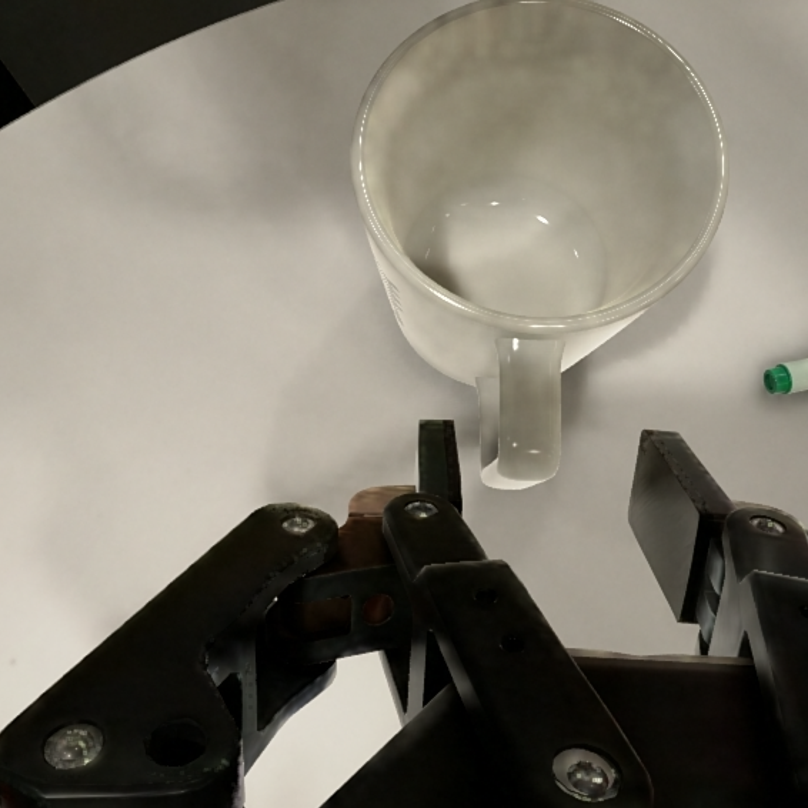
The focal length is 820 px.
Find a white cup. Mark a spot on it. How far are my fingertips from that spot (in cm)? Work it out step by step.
Where the fingertips would meet: pixel (540, 464), depth ≈ 17.2 cm
White cup: pixel (478, 226), depth ≈ 28.6 cm
Ahead = object depth - fingertip depth = 28.6 - 17.2 = 11.4 cm
Right of the fingertips ≈ 0.0 cm
Down from the fingertips ≈ -7.6 cm
Straight-line distance = √(ahead² + right² + down²) = √(11.4² + 0.0² + (-7.6)²) = 13.7 cm
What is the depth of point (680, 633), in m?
0.262
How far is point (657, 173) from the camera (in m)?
0.227
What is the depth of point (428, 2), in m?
0.320
